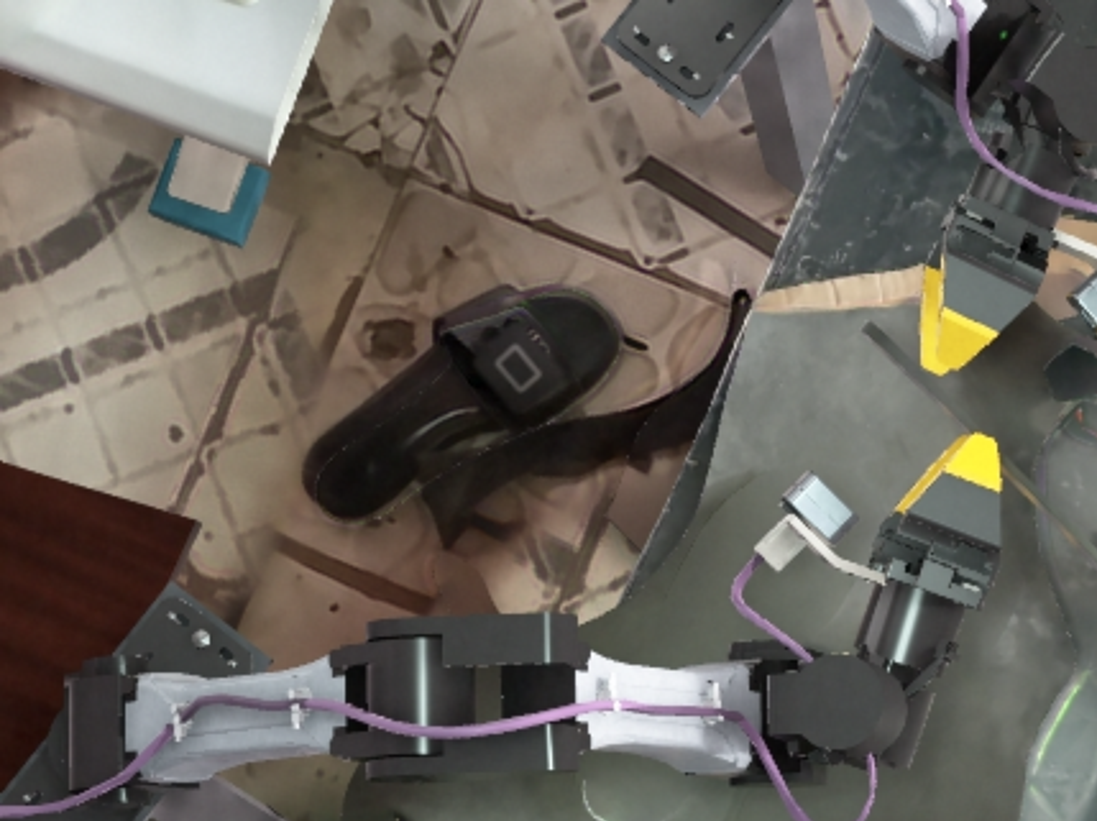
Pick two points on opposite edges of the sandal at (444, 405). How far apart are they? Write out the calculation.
True span ≈ 24.8 cm
Opposite edges: (317, 476), (608, 314)
Apparent span = √((608 - 317)² + (476 - 314)²) = 333 px
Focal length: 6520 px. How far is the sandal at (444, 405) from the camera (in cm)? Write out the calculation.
Distance = focal length · true span / apparent span = 6520 · 24.8 / 333 = 485.6 cm
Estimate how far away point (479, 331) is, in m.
4.825
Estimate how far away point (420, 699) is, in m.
3.712
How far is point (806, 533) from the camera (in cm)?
385.9
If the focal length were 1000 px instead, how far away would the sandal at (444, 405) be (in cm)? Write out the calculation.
Distance = focal length · true span / apparent span = 1000 · 24.8 / 333 = 74.5 cm
